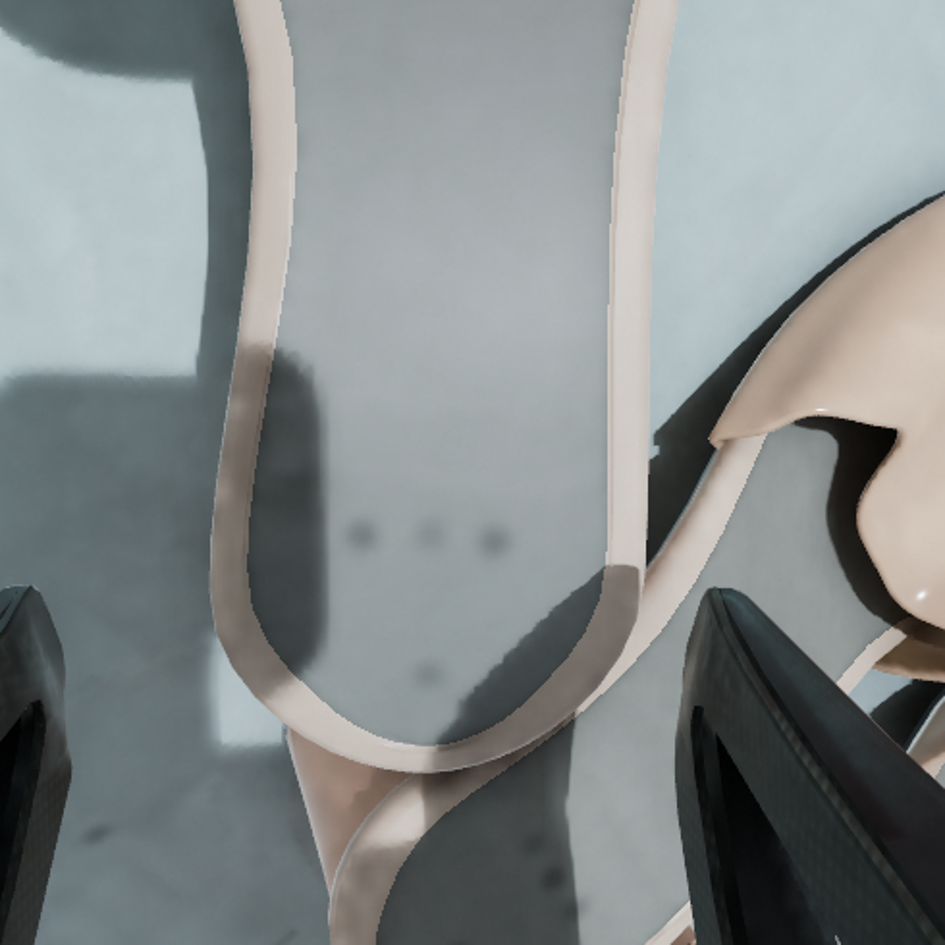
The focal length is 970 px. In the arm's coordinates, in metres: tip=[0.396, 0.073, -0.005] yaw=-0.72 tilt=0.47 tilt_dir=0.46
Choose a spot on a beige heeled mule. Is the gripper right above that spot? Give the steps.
Beige heeled mule: pixel (504, 363)
Where the gripper would land: (343, 568)
Offset right in the picture ~ 0.020 m
Offset up in the picture ~ 0.026 m
Picture right, in the arm's axes = (cos(yaw), sin(yaw)) = (cos(-0.72), sin(-0.72)) = (0.752, -0.659)
Picture up, in the arm's axes = (-sin(yaw), cos(yaw)) = (0.659, 0.752)
Move = offset right * picture right + offset up * picture up = 0.020 * (0.752, -0.659) + 0.026 * (0.659, 0.752) = (0.032, 0.006) m
New position = tip + move = (0.396, 0.073) + (0.032, 0.006) = (0.428, 0.079) m
Distance to move = sqrt(0.032**2 + 0.006**2) = 0.033 m
Lined up (within 0.02 m)? 0.033 >= 0.02, so no
